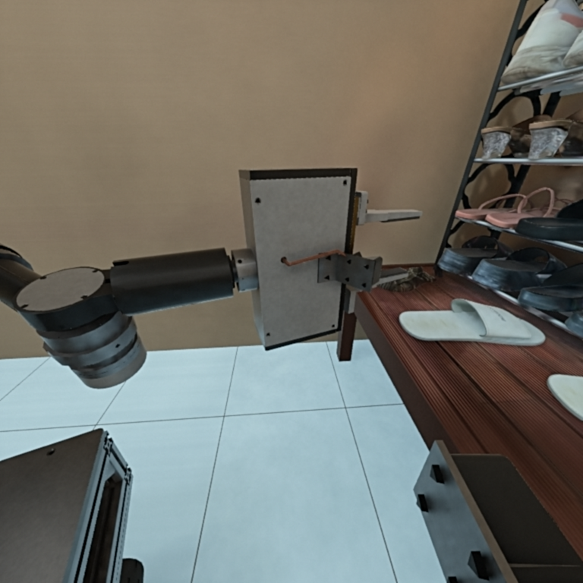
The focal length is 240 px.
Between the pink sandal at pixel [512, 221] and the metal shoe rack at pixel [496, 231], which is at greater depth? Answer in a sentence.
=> It's the metal shoe rack.
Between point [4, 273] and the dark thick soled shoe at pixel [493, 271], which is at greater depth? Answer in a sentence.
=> It's the dark thick soled shoe at pixel [493, 271].
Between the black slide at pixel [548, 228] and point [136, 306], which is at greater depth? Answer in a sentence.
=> It's the black slide at pixel [548, 228].
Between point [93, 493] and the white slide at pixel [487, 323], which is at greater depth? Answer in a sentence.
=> It's the white slide at pixel [487, 323].
